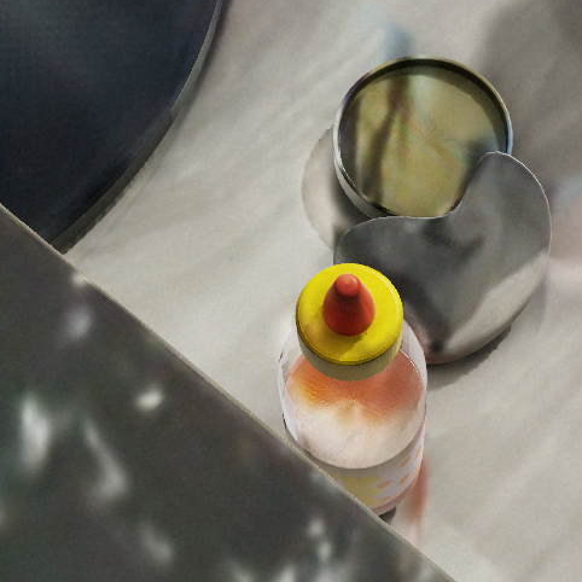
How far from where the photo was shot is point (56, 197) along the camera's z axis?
0.772 metres

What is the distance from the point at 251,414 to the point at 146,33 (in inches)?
12.00

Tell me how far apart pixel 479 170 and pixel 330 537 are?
0.912 ft

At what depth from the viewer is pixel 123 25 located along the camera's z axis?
2.585 feet

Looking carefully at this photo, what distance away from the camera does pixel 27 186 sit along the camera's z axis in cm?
77.0

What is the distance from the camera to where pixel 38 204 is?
770 millimetres

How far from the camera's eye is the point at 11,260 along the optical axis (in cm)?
53.8

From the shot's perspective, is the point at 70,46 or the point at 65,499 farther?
the point at 70,46

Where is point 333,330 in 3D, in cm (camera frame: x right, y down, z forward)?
(1.2, 1.1, 57.6)

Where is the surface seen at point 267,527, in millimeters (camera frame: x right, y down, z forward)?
(-6, 61, 510)

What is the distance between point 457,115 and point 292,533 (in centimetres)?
31.9

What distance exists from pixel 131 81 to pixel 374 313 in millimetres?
242

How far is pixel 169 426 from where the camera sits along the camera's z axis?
52.0 centimetres

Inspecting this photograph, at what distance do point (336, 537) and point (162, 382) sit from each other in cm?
6.2

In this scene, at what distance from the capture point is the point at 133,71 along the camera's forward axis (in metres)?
0.785

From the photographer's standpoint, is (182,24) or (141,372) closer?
(141,372)

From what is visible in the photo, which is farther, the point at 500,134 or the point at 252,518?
the point at 500,134

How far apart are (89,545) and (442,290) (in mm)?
274

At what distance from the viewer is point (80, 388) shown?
1.721ft

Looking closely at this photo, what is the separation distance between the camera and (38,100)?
775mm

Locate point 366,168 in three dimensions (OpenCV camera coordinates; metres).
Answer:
(0.030, -0.049, 0.785)
